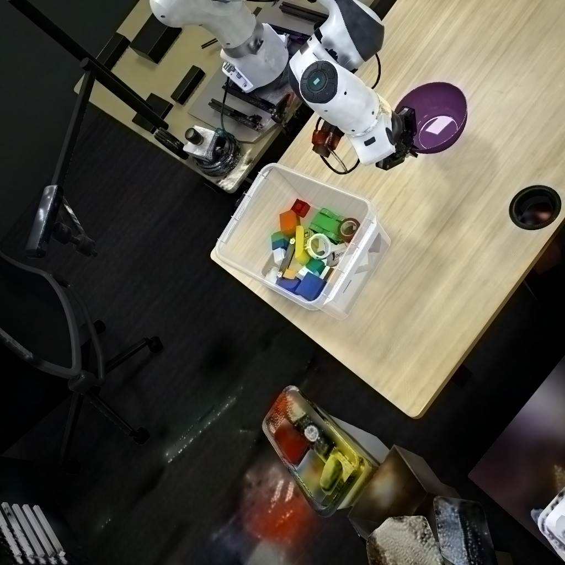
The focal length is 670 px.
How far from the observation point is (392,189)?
4.748 ft

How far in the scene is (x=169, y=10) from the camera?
1.542m

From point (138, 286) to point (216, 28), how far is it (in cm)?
158.4

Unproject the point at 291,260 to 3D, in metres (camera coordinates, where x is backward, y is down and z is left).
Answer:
(-1.482, -0.048, -0.019)

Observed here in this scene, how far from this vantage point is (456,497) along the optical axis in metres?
1.918

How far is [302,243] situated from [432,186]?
29.9 cm

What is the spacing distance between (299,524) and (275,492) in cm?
14.2

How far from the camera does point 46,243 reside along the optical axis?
1416 mm

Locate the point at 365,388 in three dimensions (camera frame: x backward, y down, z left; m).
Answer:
(-2.257, 0.355, -0.279)

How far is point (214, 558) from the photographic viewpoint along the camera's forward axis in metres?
2.313

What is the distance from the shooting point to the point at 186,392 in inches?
104.31

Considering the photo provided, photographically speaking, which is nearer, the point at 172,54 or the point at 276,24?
the point at 276,24

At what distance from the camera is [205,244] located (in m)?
2.897

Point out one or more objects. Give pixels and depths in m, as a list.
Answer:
- clear container [366, 248]: 1.280 m
- dark bar [287, 255]: 1.487 m
- orange toy [287, 228]: 1.496 m

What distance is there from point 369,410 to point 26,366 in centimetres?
126.0

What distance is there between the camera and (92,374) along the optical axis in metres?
2.335

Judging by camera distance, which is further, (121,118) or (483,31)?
(121,118)

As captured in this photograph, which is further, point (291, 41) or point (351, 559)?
point (351, 559)
